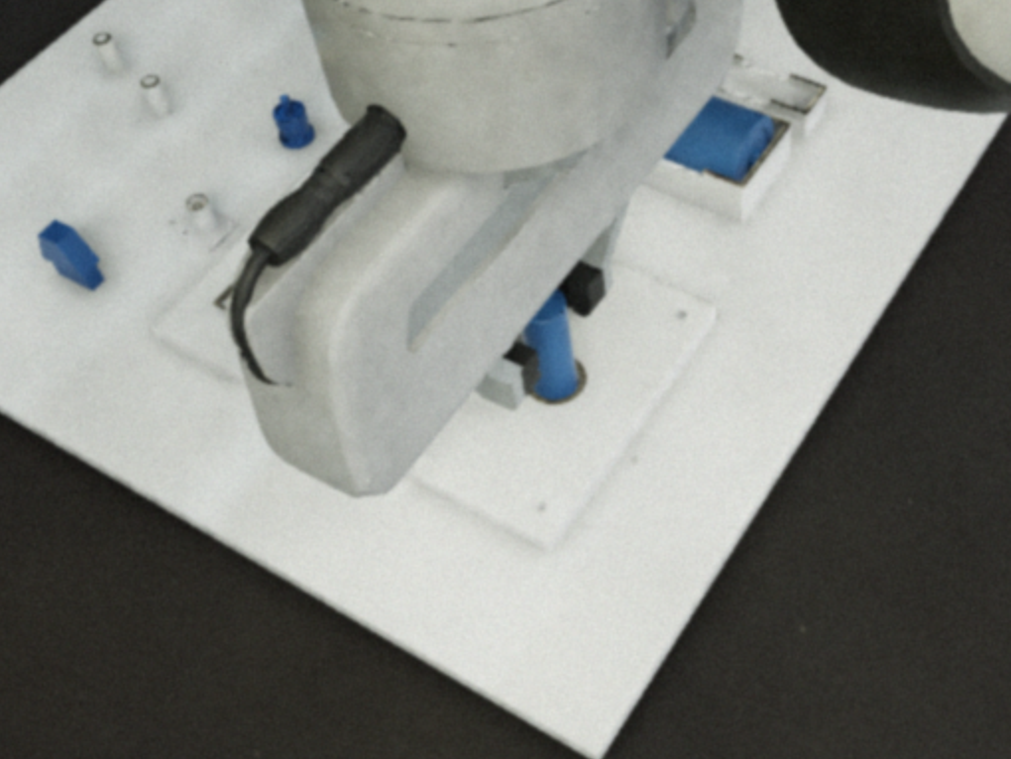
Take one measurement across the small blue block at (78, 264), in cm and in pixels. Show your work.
True size: about 2.9 cm
Edge pixels: (43, 229), (99, 285)
Apparent size = sqrt((99 - 43)^2 + (285 - 229)^2) = 79 px
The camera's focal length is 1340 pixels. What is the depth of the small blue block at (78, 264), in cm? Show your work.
Distance = focal length * true size / apparent size = 1340 * 2.9 / 79 = 49.2 cm
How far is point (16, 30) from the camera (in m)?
0.617
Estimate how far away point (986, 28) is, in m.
0.208
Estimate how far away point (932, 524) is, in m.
0.437
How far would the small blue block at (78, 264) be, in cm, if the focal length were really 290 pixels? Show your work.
Distance = focal length * true size / apparent size = 290 * 2.9 / 79 = 10.6 cm
